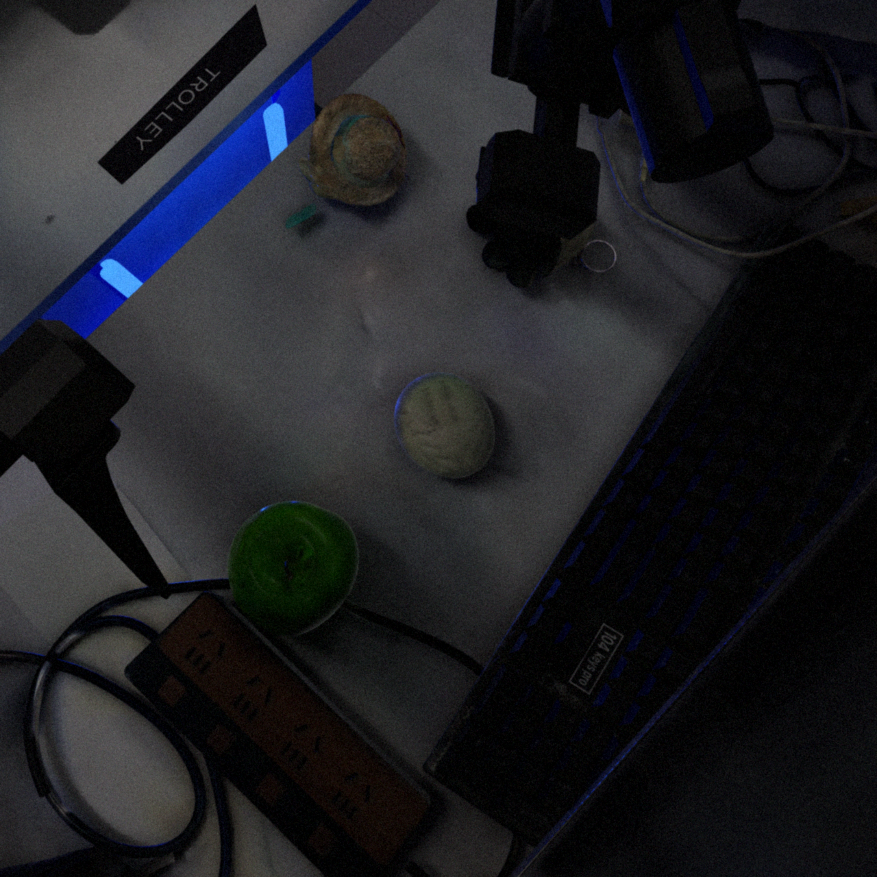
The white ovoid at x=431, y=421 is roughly 2.4 inches across.
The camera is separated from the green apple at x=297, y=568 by 24.8 inches.
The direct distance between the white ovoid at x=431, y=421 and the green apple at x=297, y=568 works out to 4.8 inches.
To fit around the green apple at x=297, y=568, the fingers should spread 3.0 inches.
